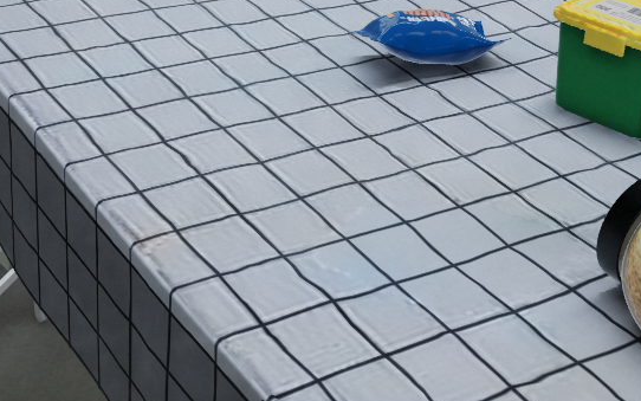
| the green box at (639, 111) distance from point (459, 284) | 8 in |
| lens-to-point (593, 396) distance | 21 in |
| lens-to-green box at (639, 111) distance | 29 in |
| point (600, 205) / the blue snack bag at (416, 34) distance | 7 in |
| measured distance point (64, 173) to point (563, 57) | 13 in |
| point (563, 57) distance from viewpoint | 30 in |
